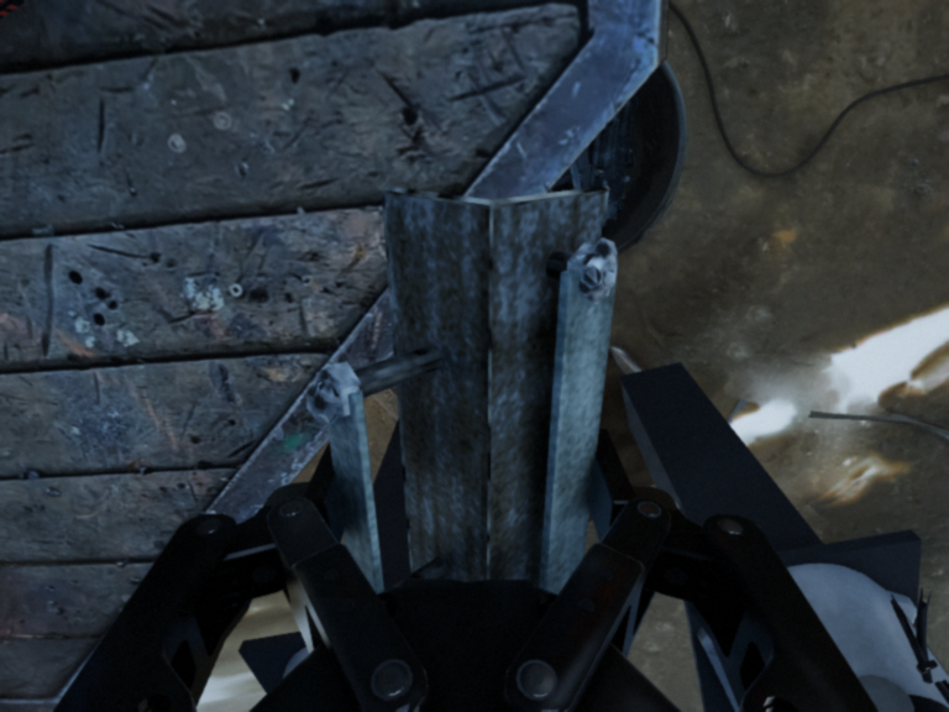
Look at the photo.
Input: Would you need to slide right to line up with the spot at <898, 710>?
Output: Yes.
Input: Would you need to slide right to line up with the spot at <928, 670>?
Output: Yes.
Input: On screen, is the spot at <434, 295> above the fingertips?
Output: Yes.
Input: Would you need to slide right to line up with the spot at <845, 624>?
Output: Yes.
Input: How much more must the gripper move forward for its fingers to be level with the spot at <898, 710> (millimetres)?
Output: 55 mm from the fingertips.
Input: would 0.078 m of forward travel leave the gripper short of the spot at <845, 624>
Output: Yes.
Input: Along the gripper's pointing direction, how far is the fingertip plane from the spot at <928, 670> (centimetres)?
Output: Approximately 6.2 cm.
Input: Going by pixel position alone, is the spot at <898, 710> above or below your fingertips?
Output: In the image, the spot at <898, 710> is below the fingertips.
